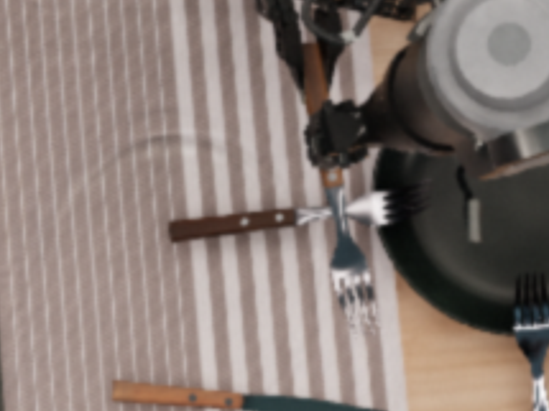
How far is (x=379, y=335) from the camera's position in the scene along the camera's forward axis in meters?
1.671

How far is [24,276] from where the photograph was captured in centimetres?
169.6

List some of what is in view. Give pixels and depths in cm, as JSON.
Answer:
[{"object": "knife", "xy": [172, 394], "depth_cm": 166.2}, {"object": "wooden handled utensil", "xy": [353, 264], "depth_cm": 152.8}]

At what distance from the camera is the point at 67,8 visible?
1734 millimetres

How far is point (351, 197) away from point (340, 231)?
17.7 centimetres

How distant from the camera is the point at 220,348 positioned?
5.500 ft

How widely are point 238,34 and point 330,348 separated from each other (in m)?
0.253

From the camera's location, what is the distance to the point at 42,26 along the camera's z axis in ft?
5.683

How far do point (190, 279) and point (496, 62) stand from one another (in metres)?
0.581

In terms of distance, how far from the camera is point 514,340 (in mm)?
1665

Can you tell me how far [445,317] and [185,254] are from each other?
201 mm

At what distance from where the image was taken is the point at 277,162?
1.700 meters

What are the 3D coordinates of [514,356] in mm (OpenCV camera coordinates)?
(177, 111, 1663)

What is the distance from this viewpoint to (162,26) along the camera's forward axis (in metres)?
1.726

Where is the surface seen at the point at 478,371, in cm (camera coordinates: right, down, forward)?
(15.1, 12.3, 166.3)
